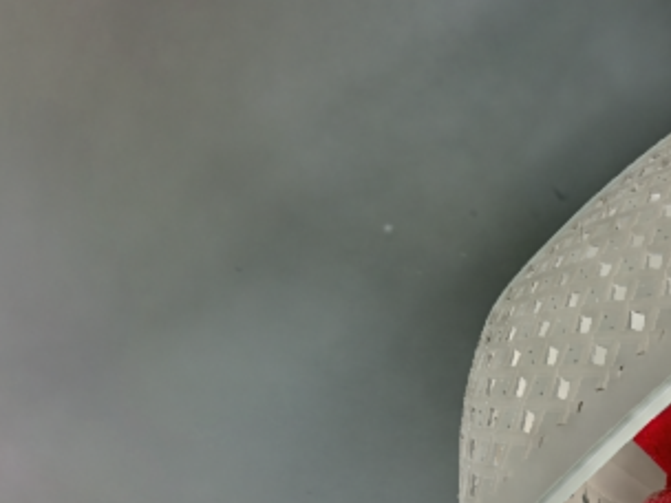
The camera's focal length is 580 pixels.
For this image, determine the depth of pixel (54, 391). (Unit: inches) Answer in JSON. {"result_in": 12.5}
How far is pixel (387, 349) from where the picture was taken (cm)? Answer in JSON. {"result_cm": 28.1}
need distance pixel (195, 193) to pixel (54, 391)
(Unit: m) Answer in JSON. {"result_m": 0.160}
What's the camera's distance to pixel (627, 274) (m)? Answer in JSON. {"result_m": 0.133}
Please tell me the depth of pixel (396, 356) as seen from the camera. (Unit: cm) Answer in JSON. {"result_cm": 28.2}
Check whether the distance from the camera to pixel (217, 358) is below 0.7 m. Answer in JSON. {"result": true}
